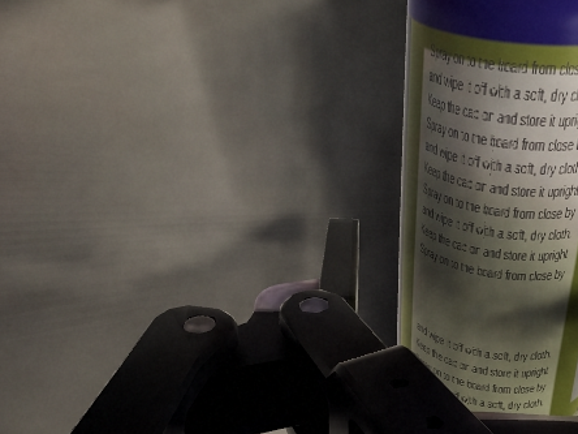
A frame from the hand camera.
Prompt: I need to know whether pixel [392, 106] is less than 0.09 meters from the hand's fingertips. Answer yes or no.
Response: Yes

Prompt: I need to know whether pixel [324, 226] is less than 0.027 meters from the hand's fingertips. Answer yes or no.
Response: No

